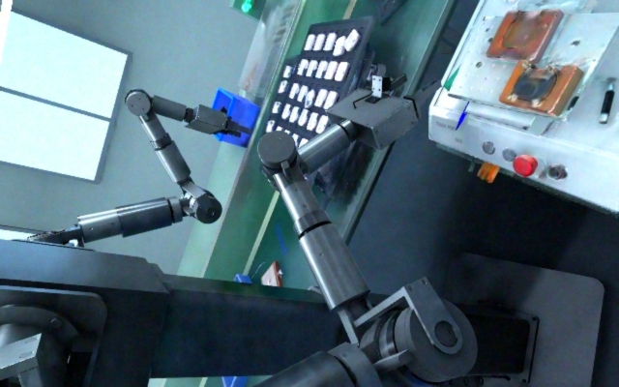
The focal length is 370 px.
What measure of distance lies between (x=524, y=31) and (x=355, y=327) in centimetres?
47.4

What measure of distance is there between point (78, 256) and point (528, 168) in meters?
0.729

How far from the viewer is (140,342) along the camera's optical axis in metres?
0.507

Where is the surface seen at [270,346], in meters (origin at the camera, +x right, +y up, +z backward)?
(-0.072, -0.280, -0.678)

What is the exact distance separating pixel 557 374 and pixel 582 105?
0.875 meters

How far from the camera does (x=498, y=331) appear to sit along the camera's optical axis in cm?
101.9

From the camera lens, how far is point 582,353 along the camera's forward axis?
986mm

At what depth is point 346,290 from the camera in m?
0.466

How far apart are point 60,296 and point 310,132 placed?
24.71 inches

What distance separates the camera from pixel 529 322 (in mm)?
1102

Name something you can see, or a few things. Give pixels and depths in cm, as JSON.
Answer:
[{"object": "red emergency stop button", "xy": [522, 166], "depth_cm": 54.1}]

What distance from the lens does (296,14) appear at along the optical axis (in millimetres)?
1463

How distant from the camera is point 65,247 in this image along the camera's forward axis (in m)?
0.707

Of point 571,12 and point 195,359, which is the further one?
point 195,359

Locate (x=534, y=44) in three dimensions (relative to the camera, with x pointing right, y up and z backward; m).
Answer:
(0.308, 0.205, -0.508)

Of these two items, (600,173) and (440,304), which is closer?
(440,304)

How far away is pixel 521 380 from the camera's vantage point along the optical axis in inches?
42.69

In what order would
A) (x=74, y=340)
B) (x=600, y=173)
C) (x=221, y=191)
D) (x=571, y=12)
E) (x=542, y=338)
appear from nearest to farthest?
(x=74, y=340) → (x=600, y=173) → (x=571, y=12) → (x=542, y=338) → (x=221, y=191)
